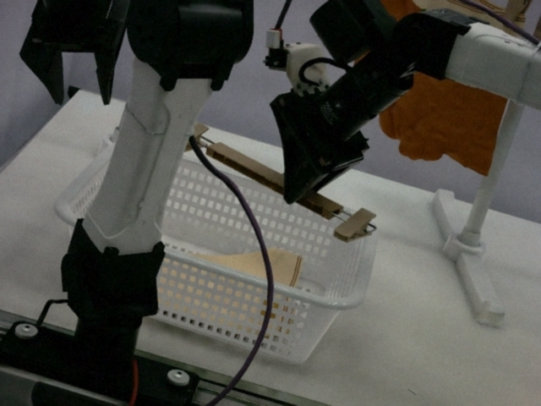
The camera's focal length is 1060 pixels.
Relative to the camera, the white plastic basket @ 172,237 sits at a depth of 5 feet.
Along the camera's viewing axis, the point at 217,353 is 4 feet out.
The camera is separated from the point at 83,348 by 3 feet.
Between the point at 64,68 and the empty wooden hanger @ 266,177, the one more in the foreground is the empty wooden hanger @ 266,177.
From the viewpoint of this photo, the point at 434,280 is 5 feet away.
